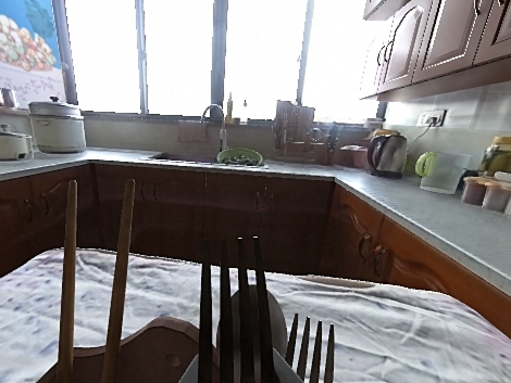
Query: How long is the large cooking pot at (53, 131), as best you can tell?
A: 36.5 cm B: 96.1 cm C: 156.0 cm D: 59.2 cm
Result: A: 36.5 cm
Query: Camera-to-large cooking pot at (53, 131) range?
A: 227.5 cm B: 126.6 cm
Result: B: 126.6 cm
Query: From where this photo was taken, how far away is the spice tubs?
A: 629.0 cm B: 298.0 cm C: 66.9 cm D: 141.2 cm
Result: C: 66.9 cm
